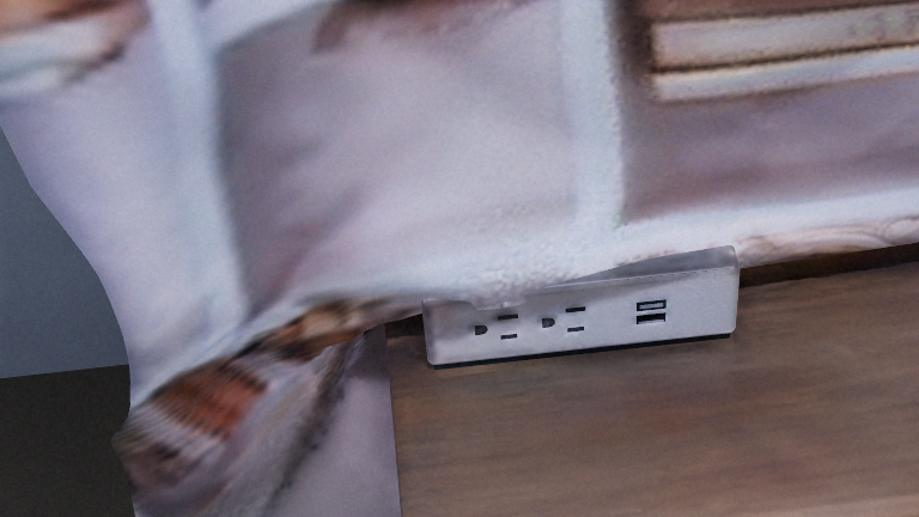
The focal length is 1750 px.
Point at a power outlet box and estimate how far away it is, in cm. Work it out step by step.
Pixel: (476, 336)
Edges: (423, 325), (738, 290)
Size in the image = √((738 - 423)² + (325 - 290)²) = 317 px
True size ≈ 13.8 cm
Depth = focal length · true size / size in the image = 1750 · 13.8 / 317 = 76.2 cm
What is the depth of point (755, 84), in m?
0.72
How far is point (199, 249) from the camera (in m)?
0.67
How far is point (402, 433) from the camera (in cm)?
76.5
